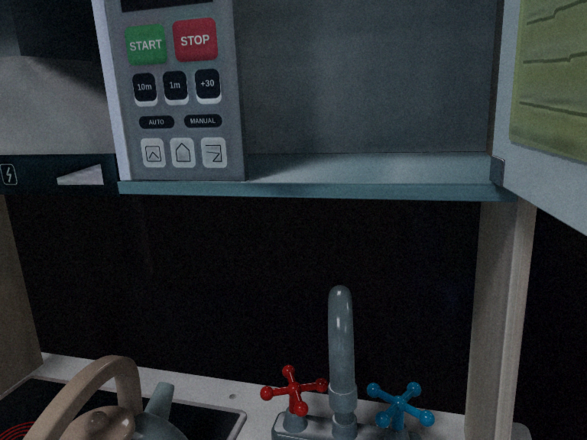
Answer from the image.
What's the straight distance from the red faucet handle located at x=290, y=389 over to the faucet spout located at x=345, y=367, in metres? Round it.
Approximately 0.11 m.
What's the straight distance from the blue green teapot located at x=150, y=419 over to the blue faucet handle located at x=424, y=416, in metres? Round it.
Approximately 0.21 m.
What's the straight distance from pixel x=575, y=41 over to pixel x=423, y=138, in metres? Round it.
Approximately 0.20 m.
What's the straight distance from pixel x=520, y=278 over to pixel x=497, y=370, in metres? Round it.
Approximately 0.06 m.
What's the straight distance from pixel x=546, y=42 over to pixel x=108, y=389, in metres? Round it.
Approximately 0.50 m.
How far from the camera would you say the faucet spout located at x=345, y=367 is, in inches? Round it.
Approximately 11 in.
